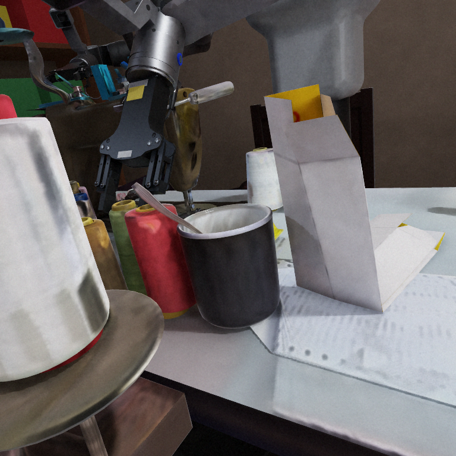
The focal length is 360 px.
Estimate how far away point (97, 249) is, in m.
0.33
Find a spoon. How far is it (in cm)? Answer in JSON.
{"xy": [136, 186], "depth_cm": 30.2}
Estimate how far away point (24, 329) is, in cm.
14.3
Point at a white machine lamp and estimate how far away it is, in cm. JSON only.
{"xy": [204, 92], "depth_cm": 56.7}
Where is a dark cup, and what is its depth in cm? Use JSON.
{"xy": [243, 244], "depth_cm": 28.3}
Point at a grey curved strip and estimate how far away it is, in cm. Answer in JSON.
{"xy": [31, 52], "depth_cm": 65.4}
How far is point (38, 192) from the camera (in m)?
0.14
